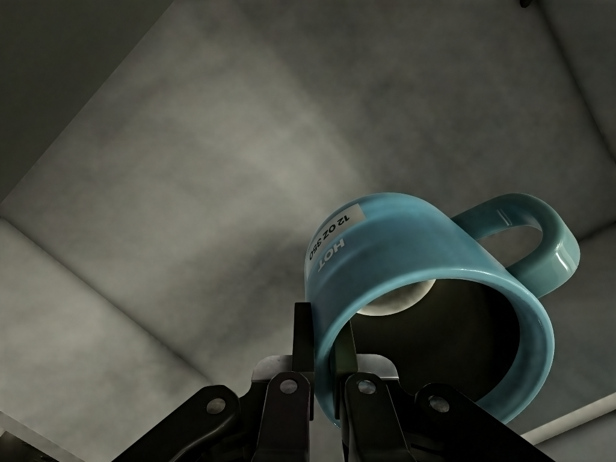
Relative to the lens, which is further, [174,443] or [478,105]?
[478,105]

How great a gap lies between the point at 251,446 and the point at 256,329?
7.25 inches

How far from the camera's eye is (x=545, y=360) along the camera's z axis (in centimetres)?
10.9

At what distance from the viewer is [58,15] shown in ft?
0.17

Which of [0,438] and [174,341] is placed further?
[0,438]

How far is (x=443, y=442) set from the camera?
3.10 inches

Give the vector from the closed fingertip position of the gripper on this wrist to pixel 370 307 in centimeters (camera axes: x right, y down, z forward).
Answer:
(3.2, 0.7, 5.8)

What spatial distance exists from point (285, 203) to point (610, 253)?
0.698ft

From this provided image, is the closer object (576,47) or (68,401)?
(576,47)

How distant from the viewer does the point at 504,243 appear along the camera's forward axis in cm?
23.2

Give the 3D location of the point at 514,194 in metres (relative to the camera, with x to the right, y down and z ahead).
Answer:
(0.081, -0.015, 0.129)

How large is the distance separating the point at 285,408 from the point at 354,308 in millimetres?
33

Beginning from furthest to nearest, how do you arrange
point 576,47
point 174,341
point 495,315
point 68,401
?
point 174,341, point 68,401, point 576,47, point 495,315

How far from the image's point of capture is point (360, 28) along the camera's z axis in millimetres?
182

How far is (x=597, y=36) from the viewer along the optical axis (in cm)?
15.9

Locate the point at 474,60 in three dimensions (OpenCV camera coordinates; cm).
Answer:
(9.6, -9.8, 18.7)

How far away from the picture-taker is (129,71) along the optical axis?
19.2 cm

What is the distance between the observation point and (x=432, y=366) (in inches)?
5.96

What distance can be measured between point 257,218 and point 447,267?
0.15m

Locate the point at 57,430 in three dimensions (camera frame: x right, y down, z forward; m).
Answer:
(-0.139, 0.111, 0.182)

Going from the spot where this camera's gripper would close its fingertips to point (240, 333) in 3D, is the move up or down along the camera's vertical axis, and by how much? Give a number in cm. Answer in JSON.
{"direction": "down", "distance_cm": 4.6}

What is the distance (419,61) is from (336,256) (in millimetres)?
135

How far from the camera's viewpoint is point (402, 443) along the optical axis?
2.93 inches

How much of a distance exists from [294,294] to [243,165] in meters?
0.10

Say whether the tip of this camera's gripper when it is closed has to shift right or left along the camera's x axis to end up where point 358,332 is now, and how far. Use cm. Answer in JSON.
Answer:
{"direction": "right", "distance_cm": 2.2}

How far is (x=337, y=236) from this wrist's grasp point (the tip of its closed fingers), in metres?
0.04

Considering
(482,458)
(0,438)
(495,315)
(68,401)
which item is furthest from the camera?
(0,438)
